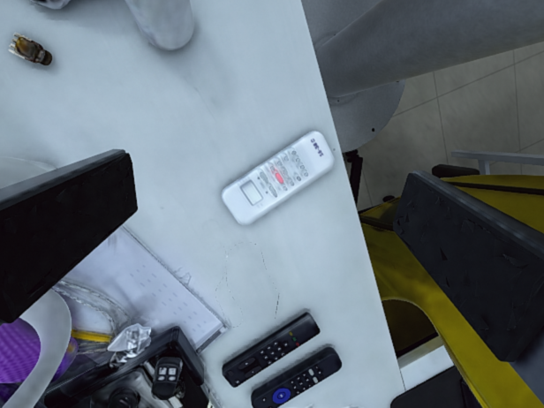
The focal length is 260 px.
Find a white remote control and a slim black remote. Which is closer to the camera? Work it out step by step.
White remote control: pixel (247, 196), depth ≈ 29.2 cm
Slim black remote: pixel (300, 335), depth ≈ 35.3 cm
Depths: 29.2 < 35.3
Closer to the camera: white remote control
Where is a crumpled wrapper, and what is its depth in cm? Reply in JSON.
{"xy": [132, 343], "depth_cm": 26.3}
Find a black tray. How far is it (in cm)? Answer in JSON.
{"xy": [172, 339], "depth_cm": 30.0}
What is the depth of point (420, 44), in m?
0.399
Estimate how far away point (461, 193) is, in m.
0.069
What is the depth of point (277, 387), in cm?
36.3
